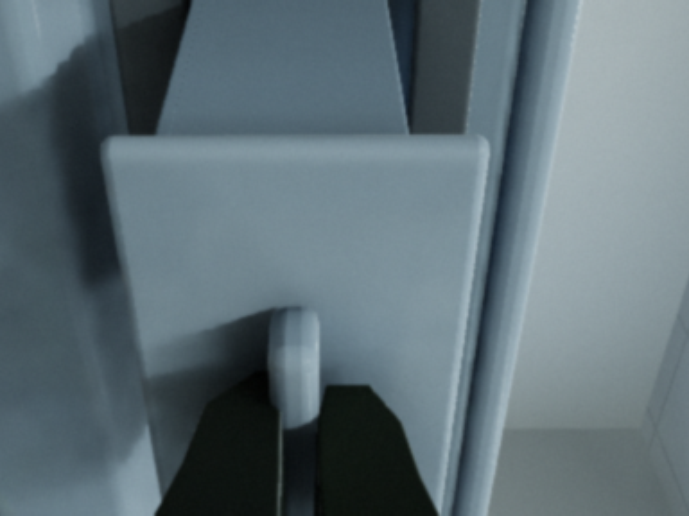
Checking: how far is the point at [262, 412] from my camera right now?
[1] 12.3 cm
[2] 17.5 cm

1

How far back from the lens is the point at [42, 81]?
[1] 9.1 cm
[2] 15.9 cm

2

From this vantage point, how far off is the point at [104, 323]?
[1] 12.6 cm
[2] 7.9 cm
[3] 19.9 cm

3

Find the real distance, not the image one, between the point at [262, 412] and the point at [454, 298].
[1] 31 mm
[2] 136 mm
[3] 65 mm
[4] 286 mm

1

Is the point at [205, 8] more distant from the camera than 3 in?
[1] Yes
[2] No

1

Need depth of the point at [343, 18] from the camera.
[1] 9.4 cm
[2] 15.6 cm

2

